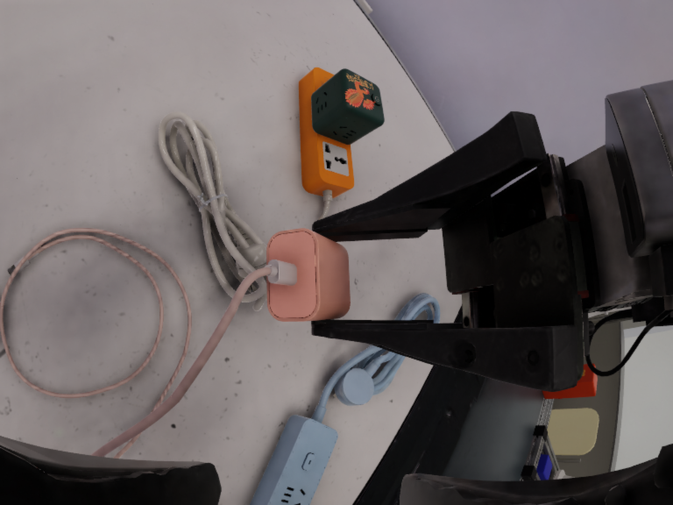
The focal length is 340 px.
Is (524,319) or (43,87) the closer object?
(524,319)

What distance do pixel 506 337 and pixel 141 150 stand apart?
0.977ft

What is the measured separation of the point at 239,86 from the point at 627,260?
0.37 meters

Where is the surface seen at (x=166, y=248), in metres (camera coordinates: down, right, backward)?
(-0.003, -0.139, -0.259)

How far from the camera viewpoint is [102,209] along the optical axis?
0.23 m

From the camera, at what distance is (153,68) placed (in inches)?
10.79

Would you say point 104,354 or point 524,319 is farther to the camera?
point 104,354

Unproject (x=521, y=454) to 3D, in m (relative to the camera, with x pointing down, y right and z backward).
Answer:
(0.459, 0.421, -0.611)

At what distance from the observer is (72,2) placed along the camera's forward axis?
21.5cm

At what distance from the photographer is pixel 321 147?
354mm

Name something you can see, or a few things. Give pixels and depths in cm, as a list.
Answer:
- light blue power strip [300, 439]: 26.7 cm
- pink plug [301, 296]: 15.3 cm
- orange power strip [331, 168]: 35.8 cm
- dark green plug adapter [358, 100]: 32.0 cm

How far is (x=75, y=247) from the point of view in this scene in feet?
0.69

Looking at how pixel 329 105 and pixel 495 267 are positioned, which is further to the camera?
pixel 329 105

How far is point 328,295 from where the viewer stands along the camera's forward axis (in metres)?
0.16

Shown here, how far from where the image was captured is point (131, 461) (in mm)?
52

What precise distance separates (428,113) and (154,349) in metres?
0.60

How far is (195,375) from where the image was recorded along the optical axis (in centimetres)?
9.2

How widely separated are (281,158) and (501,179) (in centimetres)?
27.3
